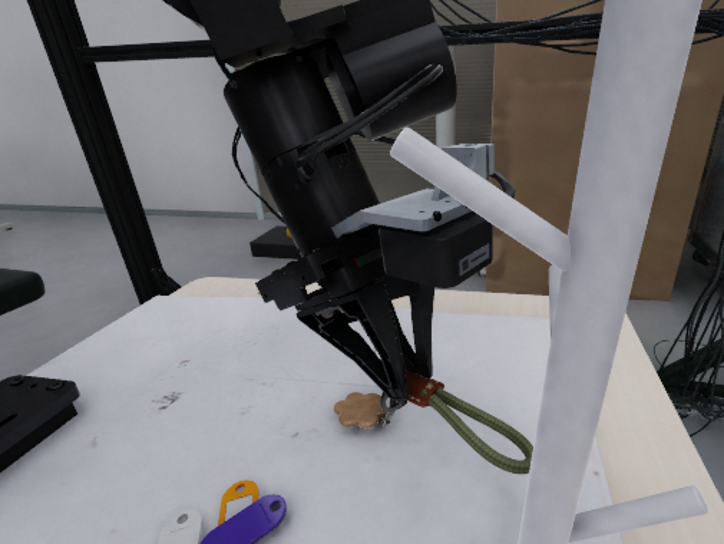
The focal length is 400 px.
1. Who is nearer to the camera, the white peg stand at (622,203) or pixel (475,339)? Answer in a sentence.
Weighing the white peg stand at (622,203) against pixel (475,339) for camera distance, the nearer is the white peg stand at (622,203).
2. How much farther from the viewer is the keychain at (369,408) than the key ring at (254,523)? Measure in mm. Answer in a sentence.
The front-to-back separation from the key ring at (254,523) back to the keychain at (369,408) is 66 millimeters.
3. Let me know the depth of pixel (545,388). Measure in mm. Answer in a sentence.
The estimated depth of pixel (545,388) from the camera is 117 millimeters.
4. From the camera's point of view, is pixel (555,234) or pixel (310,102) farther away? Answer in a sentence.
Comparing pixel (555,234) and pixel (310,102), the more distant object is pixel (310,102).
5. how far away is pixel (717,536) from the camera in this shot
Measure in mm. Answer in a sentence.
The camera sees pixel (717,536) at a depth of 212 millimeters.
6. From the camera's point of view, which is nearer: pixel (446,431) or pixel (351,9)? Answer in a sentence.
Between pixel (351,9) and pixel (446,431), the nearer to the camera turns out to be pixel (351,9).
